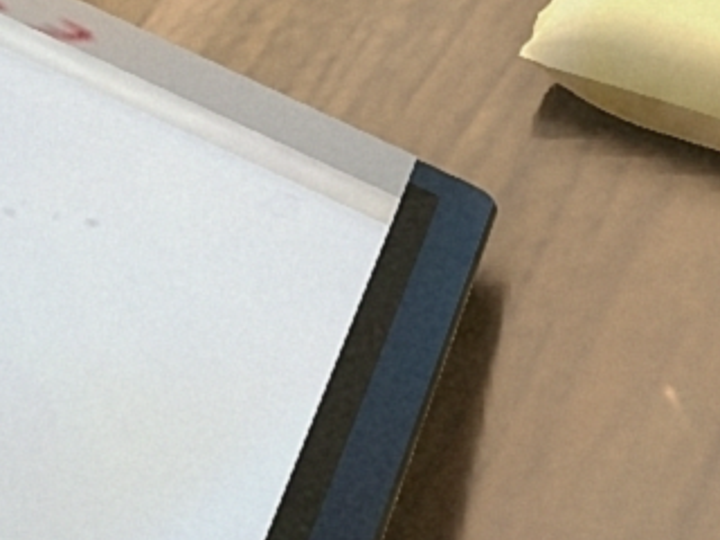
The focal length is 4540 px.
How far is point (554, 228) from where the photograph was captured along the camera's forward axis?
0.61 meters

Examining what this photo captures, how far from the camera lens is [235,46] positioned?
2.145 feet

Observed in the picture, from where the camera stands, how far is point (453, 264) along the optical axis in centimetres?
58.1

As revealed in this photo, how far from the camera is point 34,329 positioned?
529 mm

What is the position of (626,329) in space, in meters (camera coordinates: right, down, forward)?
(0.035, 0.008, 0.594)

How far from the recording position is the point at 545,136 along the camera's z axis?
62.9 cm

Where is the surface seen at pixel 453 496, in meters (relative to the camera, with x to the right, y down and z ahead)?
(0.012, 0.028, 0.572)

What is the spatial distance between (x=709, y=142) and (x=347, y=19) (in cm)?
6.6

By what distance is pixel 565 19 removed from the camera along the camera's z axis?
623mm

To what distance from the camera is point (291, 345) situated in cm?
55.0

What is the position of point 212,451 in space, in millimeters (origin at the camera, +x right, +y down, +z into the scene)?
(-17, 21, 523)

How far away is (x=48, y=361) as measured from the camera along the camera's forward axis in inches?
20.66

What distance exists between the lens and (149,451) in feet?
1.70
